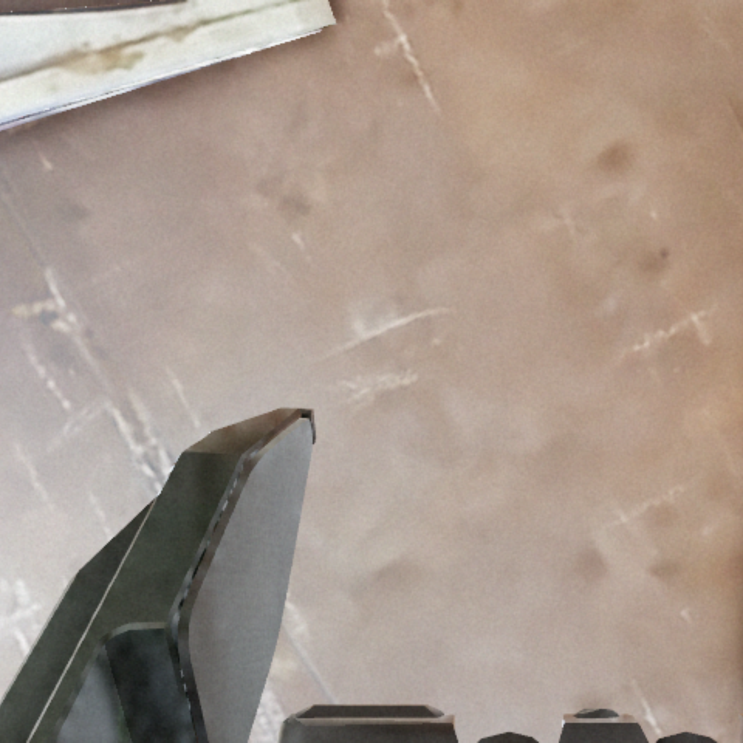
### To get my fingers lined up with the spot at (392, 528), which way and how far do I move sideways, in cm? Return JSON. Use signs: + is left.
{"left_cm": 4.0}

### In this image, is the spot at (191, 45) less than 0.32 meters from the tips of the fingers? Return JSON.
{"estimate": true}

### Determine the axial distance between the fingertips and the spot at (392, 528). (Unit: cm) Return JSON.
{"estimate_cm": 10.9}

